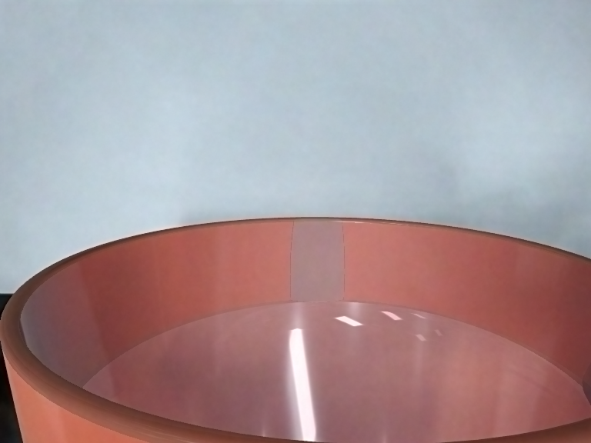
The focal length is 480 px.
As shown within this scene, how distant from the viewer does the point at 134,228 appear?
100 millimetres

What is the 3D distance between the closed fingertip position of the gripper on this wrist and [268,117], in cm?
3.6

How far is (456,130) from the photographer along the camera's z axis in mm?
99

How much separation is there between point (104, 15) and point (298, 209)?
54 millimetres

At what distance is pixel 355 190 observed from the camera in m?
0.10

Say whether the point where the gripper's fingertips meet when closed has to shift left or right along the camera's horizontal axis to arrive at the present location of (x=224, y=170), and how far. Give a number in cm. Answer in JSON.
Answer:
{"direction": "left", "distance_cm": 1.9}

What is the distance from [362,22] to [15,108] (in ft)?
0.24

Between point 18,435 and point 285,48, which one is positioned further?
point 285,48

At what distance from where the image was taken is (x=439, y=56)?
9.7cm

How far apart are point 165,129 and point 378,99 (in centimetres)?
4.4

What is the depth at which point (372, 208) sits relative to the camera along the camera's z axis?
100 millimetres

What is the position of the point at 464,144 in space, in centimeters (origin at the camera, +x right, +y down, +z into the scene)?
(3.4, -1.6, 9.9)

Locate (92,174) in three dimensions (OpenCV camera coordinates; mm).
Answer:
(-41, -10, 99)

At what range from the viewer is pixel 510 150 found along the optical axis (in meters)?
0.10

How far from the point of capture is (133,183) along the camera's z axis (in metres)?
0.10

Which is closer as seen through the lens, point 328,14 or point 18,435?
point 18,435

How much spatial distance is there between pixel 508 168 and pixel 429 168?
0.02 m

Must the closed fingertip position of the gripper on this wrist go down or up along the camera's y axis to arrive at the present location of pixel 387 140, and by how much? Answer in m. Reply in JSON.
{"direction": "up", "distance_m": 0.027}

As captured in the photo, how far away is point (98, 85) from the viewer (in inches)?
3.82

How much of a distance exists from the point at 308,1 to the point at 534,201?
0.06 m

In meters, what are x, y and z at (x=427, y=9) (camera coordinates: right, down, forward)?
(0.026, -0.042, 0.096)

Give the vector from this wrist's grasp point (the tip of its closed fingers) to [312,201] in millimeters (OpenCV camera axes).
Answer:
(-1, -15, 14)

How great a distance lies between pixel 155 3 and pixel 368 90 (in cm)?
4.6

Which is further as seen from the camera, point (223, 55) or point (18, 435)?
point (223, 55)

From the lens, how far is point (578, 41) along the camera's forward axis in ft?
0.32
